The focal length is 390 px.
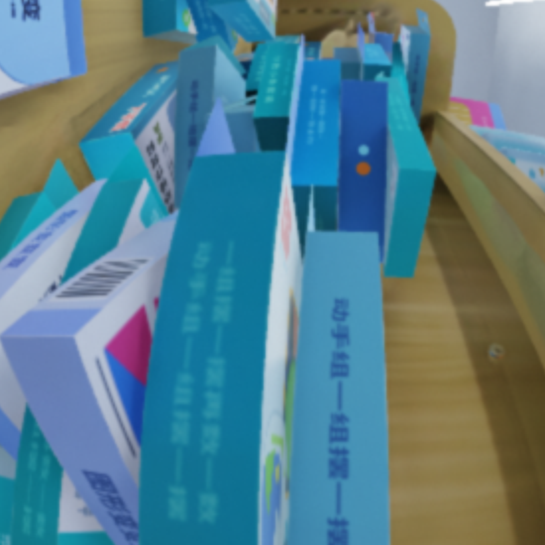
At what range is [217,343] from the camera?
0.079 metres

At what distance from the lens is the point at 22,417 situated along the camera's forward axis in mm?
96

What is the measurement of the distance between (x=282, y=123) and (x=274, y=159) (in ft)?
0.391

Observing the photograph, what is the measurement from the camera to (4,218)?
0.450 feet

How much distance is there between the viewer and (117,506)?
80 mm

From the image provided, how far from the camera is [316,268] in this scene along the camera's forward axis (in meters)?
0.125

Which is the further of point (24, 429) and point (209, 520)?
point (24, 429)

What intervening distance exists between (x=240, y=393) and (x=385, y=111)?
207 millimetres

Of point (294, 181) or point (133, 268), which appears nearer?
point (133, 268)

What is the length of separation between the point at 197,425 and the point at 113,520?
0.048 meters

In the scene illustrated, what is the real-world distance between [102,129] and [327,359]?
178 millimetres

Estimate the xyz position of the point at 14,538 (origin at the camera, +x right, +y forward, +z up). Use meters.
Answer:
(-0.076, 0.072, -0.066)

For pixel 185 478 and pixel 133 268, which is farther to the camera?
pixel 133 268

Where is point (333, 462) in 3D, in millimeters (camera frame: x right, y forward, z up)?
(14, 86, -47)

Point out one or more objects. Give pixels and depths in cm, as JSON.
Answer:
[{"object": "slim teal box", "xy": [407, 169], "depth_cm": 18.0}]

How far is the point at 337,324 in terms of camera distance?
0.111 m

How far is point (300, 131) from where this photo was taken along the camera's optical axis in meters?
0.219

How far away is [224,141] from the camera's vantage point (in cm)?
13.0
